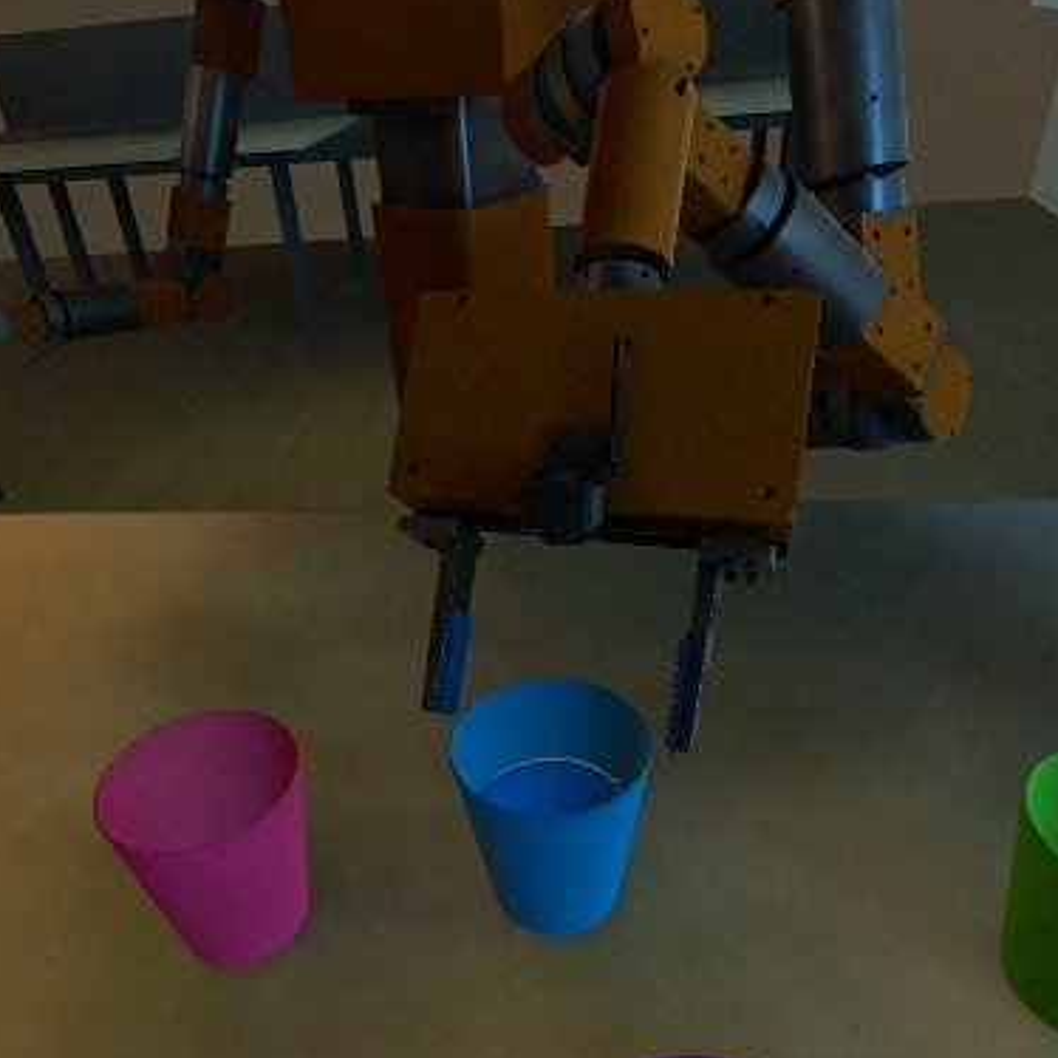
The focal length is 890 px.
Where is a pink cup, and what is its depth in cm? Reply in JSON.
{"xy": [222, 799], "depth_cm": 38.5}
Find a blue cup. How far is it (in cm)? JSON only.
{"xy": [544, 799], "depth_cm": 36.3}
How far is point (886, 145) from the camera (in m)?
0.543
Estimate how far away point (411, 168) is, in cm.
85.9
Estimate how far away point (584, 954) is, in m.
0.351
